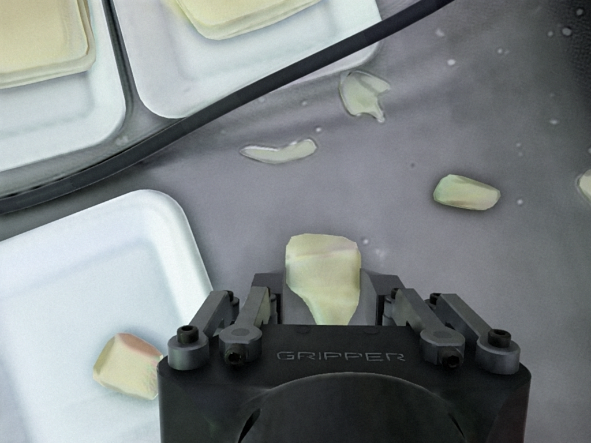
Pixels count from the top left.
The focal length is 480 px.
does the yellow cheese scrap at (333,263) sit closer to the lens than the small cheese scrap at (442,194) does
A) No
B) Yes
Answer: B
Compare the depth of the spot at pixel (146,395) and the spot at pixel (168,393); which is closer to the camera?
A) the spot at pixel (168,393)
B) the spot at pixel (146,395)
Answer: A
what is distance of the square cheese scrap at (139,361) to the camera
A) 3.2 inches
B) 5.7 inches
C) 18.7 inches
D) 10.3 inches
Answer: D
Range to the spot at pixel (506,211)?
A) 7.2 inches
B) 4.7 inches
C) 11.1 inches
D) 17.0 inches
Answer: C
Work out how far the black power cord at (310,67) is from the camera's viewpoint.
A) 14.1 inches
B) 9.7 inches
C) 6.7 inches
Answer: B
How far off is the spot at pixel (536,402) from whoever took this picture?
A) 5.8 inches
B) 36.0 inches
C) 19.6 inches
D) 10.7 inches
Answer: D
